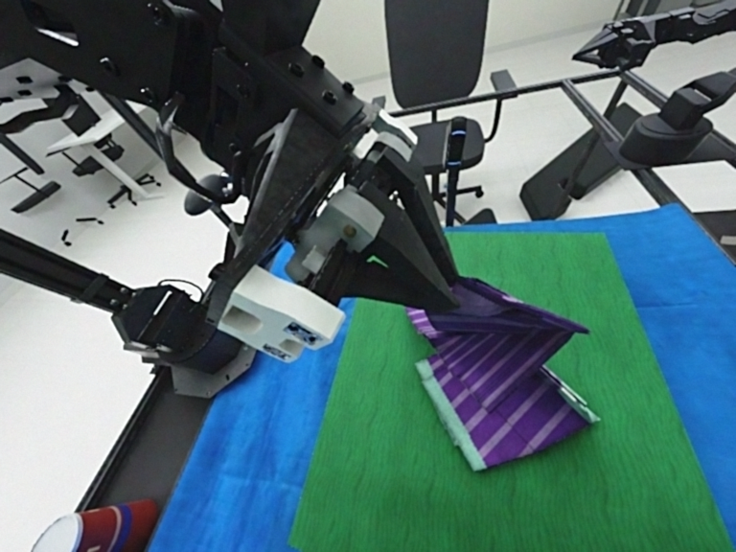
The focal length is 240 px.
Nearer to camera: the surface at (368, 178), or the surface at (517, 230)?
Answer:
The surface at (368, 178).
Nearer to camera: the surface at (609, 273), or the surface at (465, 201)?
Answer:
The surface at (609, 273).
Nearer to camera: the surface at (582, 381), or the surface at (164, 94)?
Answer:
The surface at (164, 94).
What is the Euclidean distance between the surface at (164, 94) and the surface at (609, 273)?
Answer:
0.508 metres.
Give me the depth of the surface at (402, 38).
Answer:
1.158 metres.
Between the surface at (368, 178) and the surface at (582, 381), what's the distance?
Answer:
0.352 metres.
